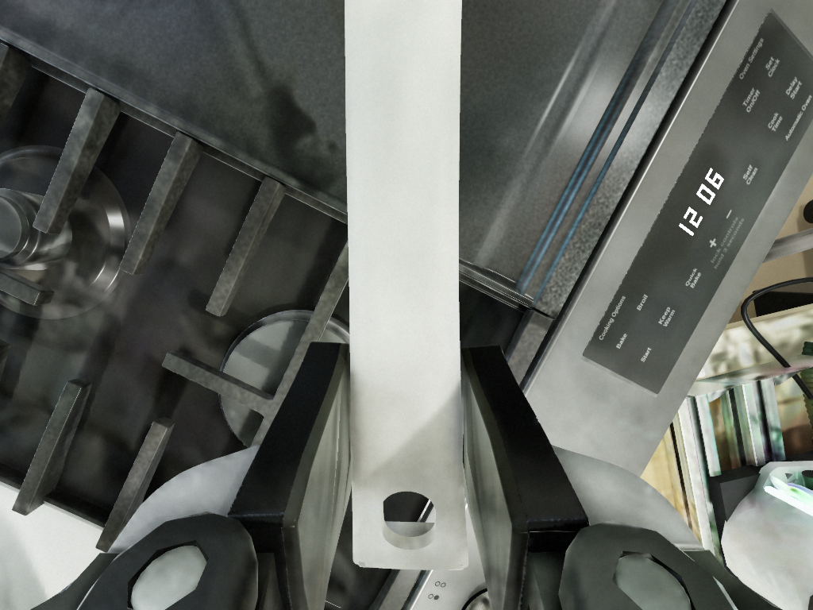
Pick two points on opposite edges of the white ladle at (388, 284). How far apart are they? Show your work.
Real size ≈ 1.8 cm
Edge pixels: (349, 285), (458, 284)
Size in the image = √((458 − 349)² + (285 − 284)²) = 109 px
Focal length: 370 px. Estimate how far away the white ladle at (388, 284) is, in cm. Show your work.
Distance = focal length × real size / size in the image = 370 × 1.8 / 109 = 6.1 cm
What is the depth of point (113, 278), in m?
0.28
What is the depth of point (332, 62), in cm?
22.2
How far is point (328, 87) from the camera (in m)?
0.22
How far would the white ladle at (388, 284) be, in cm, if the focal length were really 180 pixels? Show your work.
Distance = focal length × real size / size in the image = 180 × 1.8 / 109 = 3.0 cm
